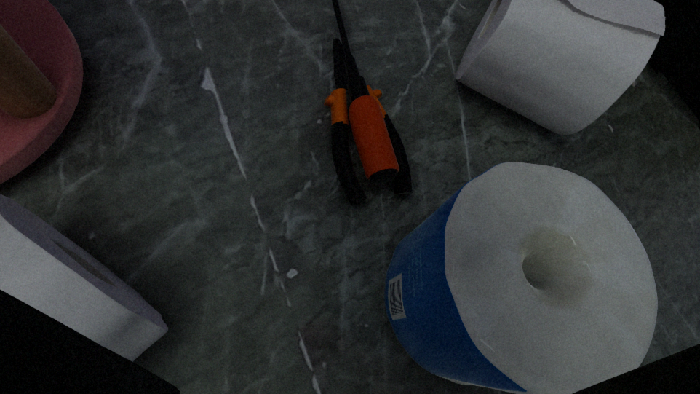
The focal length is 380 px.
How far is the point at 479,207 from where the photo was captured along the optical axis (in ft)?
0.592

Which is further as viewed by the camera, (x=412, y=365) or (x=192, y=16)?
(x=192, y=16)

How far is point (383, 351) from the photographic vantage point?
24.9cm

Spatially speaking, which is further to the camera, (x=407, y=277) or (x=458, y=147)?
(x=458, y=147)

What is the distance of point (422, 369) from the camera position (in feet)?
0.818

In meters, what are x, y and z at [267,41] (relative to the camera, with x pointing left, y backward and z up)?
(0.069, -0.321, 0.131)

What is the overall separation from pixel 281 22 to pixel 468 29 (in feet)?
0.594

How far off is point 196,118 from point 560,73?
0.867 ft

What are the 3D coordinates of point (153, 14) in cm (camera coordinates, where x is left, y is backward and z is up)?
(15.9, -30.9, 14.7)

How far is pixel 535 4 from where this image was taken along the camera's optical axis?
25.2 cm

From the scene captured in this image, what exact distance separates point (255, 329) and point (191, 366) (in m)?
0.041

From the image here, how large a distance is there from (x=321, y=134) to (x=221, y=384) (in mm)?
184

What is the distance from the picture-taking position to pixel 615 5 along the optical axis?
0.253m

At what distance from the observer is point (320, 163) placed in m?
0.289

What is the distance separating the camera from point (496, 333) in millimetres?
160

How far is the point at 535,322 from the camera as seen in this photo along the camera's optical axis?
16.4 centimetres

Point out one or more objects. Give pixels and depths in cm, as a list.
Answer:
- long nosed pliers (340,163): 27.9 cm
- paper towel roll (564,295): 17.8 cm

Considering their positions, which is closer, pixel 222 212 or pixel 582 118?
pixel 222 212
